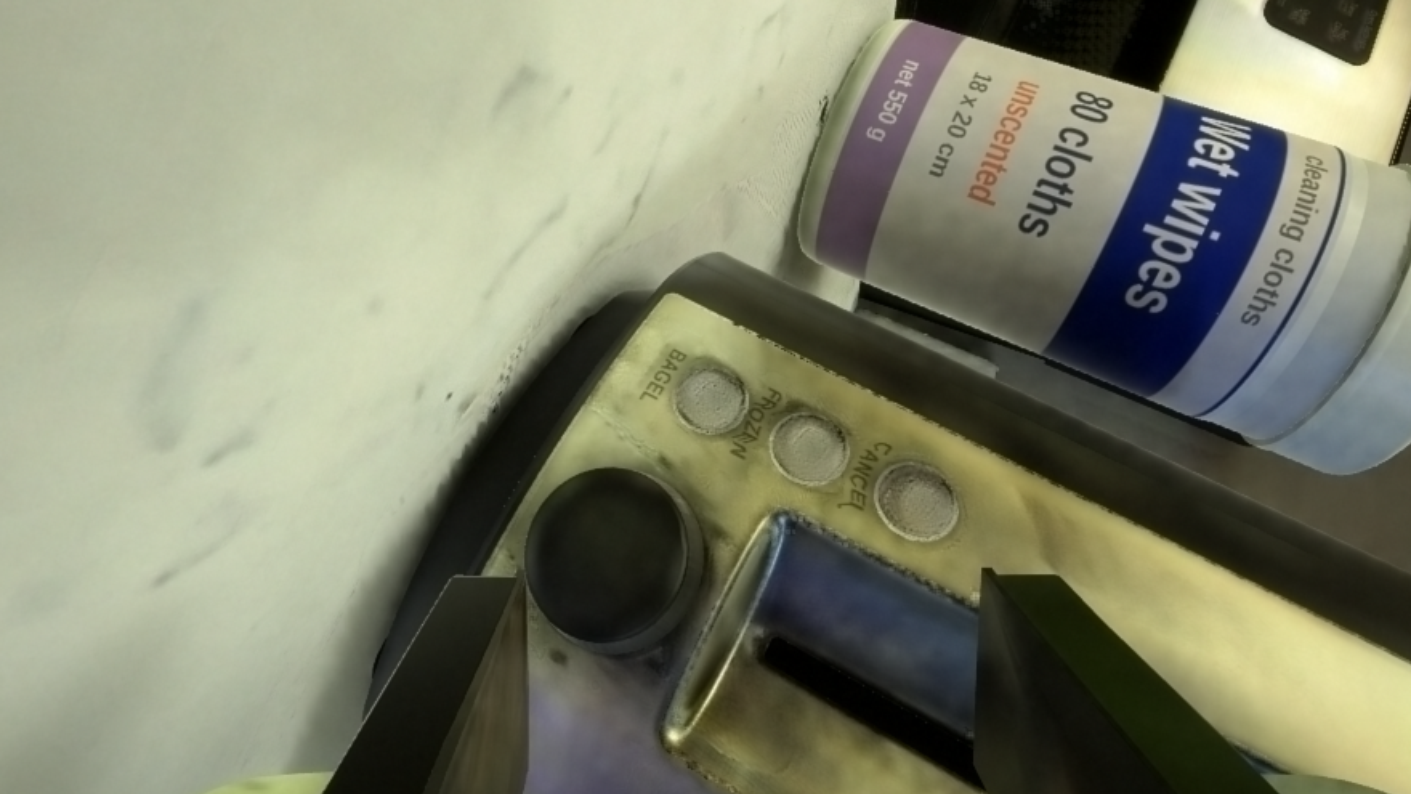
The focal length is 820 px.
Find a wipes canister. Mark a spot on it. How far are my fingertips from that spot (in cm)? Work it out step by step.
Where the fingertips would meet: pixel (751, 654), depth: about 8.6 cm
Wipes canister: pixel (1087, 239), depth: about 27.7 cm
Ahead = object depth - fingertip depth = 27.7 - 8.6 = 19.1 cm
Right of the fingertips: about 13.2 cm
Down from the fingertips: about -5.5 cm
Distance = sqrt(ahead^2 + right^2 + down^2) = sqrt(19.1^2 + 13.2^2 + (-5.5)^2) = 23.9 cm
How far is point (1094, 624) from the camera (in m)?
0.07
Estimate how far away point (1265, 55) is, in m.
0.55
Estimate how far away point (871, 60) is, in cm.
30.8
